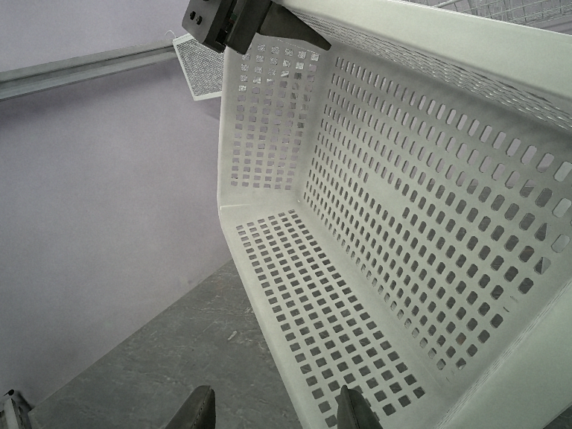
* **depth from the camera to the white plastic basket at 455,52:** 0.11 meters
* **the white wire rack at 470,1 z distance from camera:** 0.38 meters
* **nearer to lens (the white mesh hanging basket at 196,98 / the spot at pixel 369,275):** The spot at pixel 369,275
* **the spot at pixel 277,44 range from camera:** 0.33 meters
